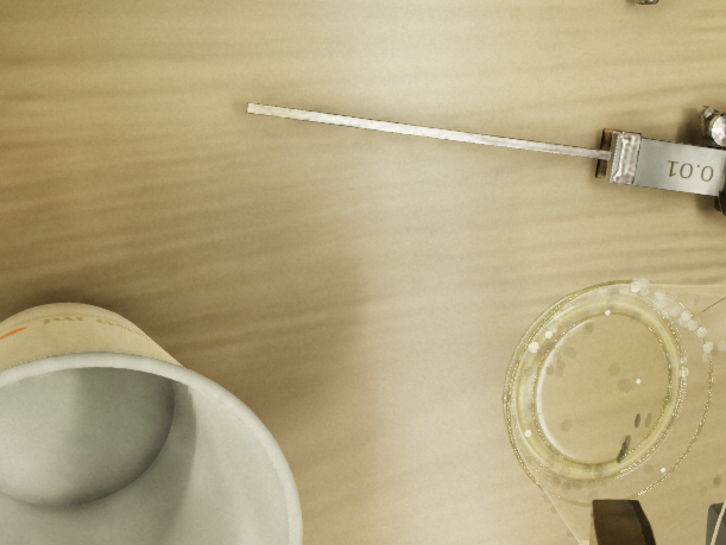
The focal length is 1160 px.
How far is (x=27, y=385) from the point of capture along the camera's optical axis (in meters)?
0.335

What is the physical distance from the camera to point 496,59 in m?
0.360

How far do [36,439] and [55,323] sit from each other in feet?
0.193

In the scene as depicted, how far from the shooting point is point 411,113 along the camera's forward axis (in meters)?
0.357

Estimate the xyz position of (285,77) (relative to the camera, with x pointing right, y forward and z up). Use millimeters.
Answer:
(-22, 344, 57)

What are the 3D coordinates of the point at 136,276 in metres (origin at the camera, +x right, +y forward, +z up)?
(-0.065, 0.344, -0.001)

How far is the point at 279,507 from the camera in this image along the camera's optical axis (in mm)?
260

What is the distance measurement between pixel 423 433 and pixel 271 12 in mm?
143

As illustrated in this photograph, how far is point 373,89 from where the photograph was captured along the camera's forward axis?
1.154 feet

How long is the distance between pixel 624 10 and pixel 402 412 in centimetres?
14.9

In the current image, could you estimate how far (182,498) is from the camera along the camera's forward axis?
0.323 meters

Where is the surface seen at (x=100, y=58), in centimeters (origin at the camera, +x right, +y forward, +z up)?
(-7.2, 32.9, 5.9)

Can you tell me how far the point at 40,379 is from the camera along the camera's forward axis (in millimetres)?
335

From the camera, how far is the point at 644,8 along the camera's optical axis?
0.371 m

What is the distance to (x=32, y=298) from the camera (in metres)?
0.337
